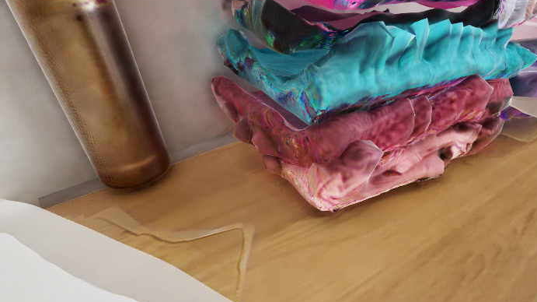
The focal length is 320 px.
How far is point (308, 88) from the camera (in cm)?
17.9
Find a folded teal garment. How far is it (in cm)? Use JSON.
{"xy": [326, 79], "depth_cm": 17.7}
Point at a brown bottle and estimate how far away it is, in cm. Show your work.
Pixel: (108, 108)
Edge pixels: (49, 84), (128, 41)
Span in the image = sqrt((128 - 49)**2 + (84 - 41)**2) = 90 px
Actual span ~ 5.8 cm
Depth = focal length * actual span / span in the image = 320 * 5.8 / 90 = 20.6 cm
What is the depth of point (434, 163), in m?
0.227
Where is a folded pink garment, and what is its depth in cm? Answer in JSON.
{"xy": [346, 177], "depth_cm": 18.6}
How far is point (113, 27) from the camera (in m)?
0.207
